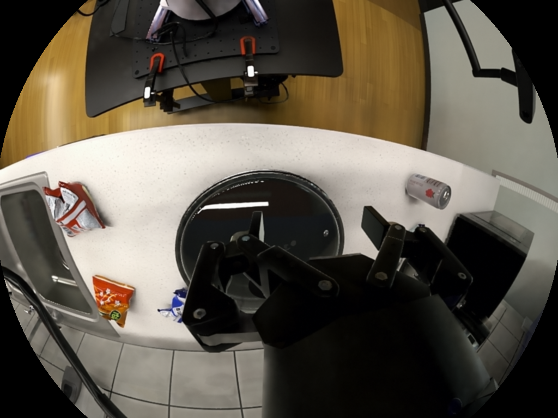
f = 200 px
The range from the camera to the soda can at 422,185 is 340 millimeters.
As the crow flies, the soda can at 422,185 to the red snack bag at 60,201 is 742 millimeters.
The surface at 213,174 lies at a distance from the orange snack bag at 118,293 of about 360 millimeters.
